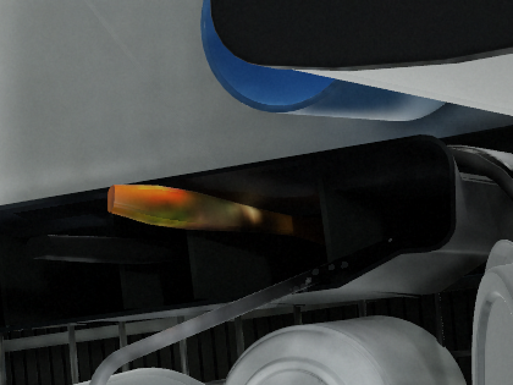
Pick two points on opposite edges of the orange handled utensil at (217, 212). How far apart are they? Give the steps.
True size ≈ 1.3 cm
Opposite edges: (215, 230), (219, 198)
Size in the image = √((219 − 215)² + (230 − 198)²) = 32 px
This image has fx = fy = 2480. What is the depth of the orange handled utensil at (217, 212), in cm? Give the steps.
Distance from the camera = focal length × true size / size in the image = 2480 × 1.3 / 32 = 100.8 cm
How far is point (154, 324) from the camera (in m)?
1.149
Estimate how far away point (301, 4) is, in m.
0.833
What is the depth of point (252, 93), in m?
1.016
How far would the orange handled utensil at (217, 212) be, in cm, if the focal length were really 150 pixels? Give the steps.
Distance from the camera = focal length × true size / size in the image = 150 × 1.3 / 32 = 6.1 cm
